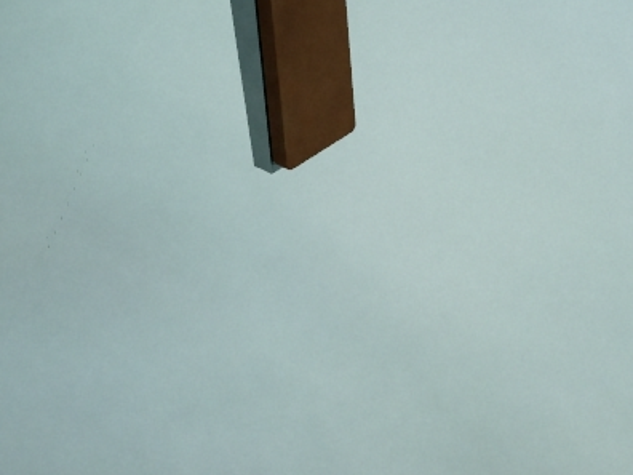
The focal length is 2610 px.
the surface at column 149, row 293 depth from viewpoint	42.9 centimetres
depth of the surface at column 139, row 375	41.0 centimetres
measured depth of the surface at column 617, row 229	44.3 centimetres
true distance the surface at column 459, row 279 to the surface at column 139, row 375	5.7 centimetres
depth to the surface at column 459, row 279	43.1 centimetres
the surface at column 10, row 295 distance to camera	42.9 centimetres
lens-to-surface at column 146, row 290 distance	43.0 centimetres
